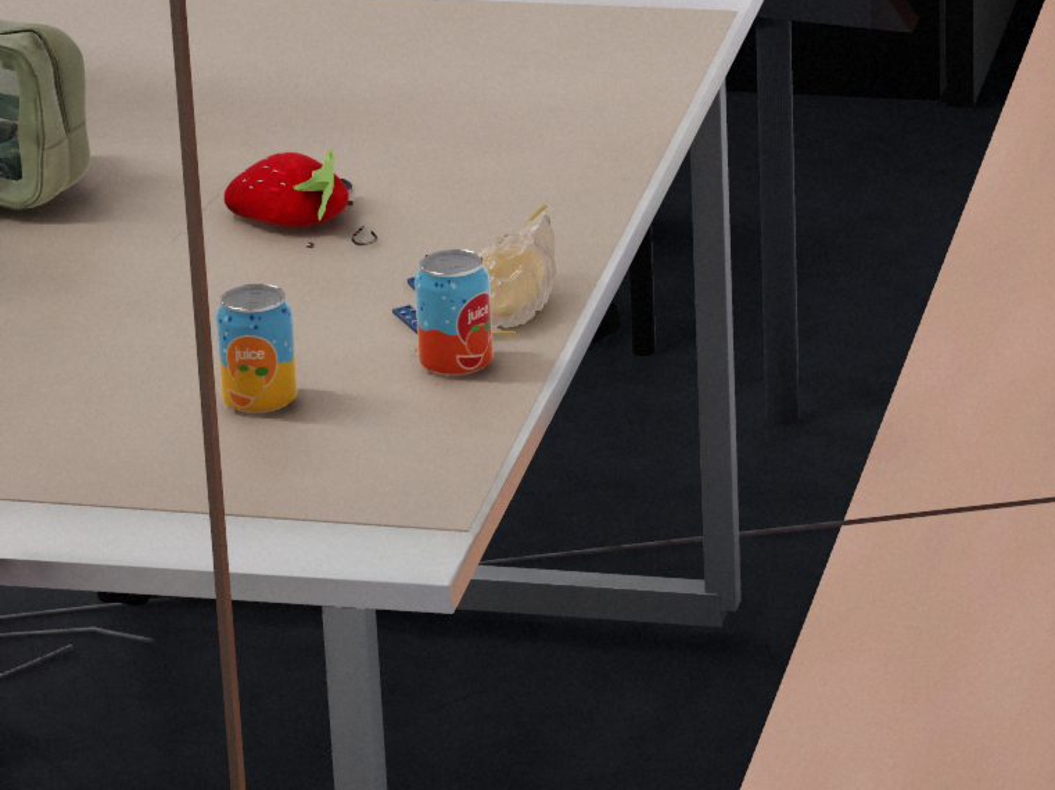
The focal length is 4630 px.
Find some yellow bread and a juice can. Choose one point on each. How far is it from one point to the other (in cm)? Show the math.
Yellow bread: pixel (515, 270), depth ≈ 389.8 cm
Juice can: pixel (463, 331), depth ≈ 379.4 cm
Offset across the image ≈ 6.2 cm
Depth offset = 389.8 − 379.4 = 10.4 cm
Straight-line distance = √(offset across the image² + depth offset²) = √(6.2² + 10.4²) = 12.1 cm
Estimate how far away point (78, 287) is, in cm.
400.7
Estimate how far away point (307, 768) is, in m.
4.79
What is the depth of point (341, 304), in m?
3.96
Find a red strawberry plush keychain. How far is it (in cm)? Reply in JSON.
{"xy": [268, 180], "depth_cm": 410.0}
